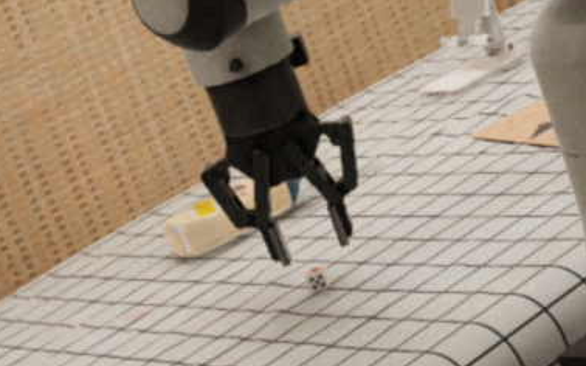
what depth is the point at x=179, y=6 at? 1.55 m.
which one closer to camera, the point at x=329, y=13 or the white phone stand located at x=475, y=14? The white phone stand located at x=475, y=14.
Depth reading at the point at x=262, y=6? 1.59 m.
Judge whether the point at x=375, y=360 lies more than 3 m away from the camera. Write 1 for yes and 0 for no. 0
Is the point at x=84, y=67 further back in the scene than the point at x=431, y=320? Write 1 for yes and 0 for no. 1
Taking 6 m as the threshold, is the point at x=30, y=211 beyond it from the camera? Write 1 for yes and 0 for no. 0
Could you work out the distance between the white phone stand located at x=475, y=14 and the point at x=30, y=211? 0.58 m.
